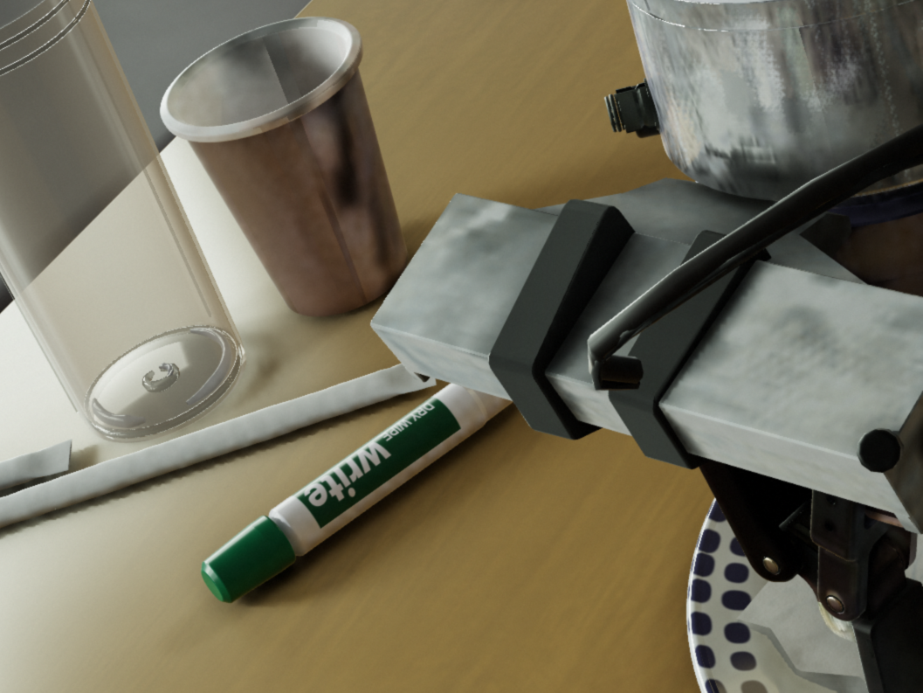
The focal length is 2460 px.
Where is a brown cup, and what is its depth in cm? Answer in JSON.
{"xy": [320, 232], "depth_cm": 87.9}
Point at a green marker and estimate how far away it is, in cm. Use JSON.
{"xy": [257, 555], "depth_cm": 77.8}
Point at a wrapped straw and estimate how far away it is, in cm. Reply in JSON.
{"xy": [267, 422], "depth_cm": 85.1}
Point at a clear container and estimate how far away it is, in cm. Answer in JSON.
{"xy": [104, 215], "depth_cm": 82.9}
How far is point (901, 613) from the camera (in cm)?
61.6
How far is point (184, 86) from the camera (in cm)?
89.4
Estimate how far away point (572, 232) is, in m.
0.49
